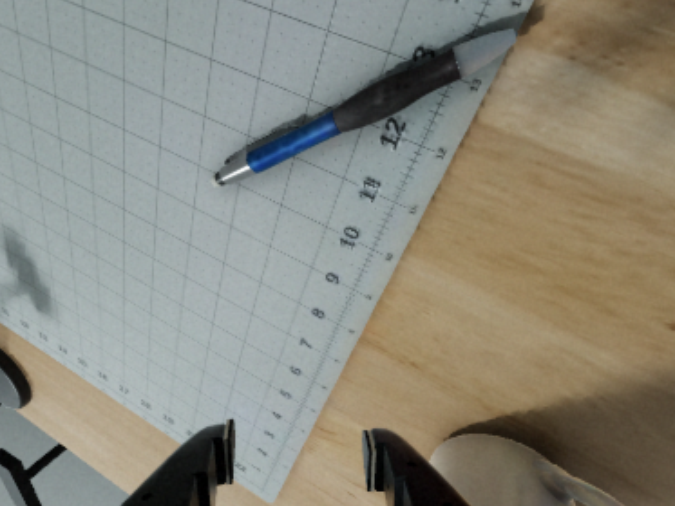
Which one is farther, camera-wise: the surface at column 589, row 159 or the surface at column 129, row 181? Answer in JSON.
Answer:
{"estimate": "surface at column 129, row 181"}
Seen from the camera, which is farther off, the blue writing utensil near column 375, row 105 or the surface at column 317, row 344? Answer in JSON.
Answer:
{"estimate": "surface at column 317, row 344"}
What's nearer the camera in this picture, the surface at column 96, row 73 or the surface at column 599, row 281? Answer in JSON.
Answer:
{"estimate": "surface at column 599, row 281"}
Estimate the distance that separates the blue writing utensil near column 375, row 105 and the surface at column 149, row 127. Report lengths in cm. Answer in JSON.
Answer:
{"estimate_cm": 13}
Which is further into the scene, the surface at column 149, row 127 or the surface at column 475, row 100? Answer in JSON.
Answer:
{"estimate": "surface at column 149, row 127"}
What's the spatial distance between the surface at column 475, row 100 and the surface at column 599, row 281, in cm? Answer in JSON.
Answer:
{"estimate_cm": 9}
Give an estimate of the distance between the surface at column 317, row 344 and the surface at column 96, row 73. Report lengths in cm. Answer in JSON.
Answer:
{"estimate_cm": 19}
